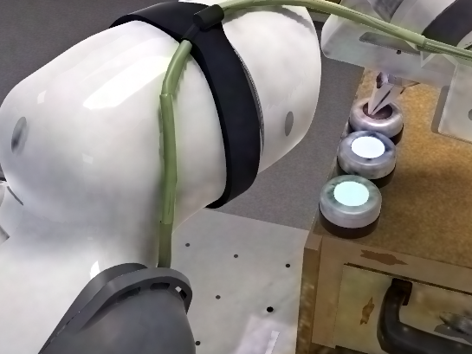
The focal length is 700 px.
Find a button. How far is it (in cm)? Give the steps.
Position in the image: (352, 209)
Opposite edges: (347, 238), (351, 174)
Size in pixels = sqrt((351 - 347)^2 + (238 - 174)^2) = 64 px
Physical size: about 7.4 cm
Depth = focal length * physical size / size in pixels = 700 * 7.4 / 64 = 80.9 cm
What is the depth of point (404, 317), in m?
0.83
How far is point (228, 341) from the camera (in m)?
1.15
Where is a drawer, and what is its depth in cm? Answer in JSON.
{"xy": [442, 313], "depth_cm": 81.0}
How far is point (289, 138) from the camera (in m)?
0.40
